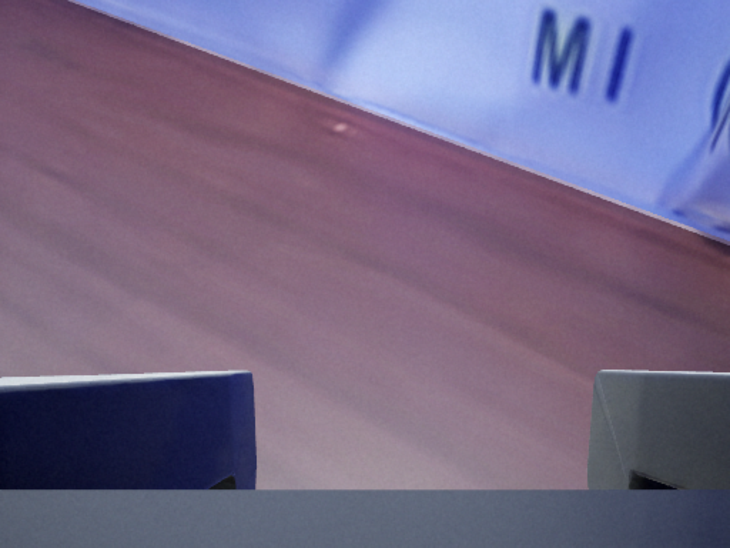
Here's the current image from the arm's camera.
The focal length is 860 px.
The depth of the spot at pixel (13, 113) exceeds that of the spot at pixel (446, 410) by 11.4 centimetres.
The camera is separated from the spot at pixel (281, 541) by 1.8 centimetres.
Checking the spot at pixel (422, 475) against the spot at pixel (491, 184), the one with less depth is the spot at pixel (422, 475).
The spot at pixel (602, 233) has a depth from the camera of 28.5 centimetres.
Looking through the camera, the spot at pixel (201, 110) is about 34.9 centimetres away.
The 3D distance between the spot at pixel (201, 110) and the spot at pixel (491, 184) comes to 12.3 centimetres.
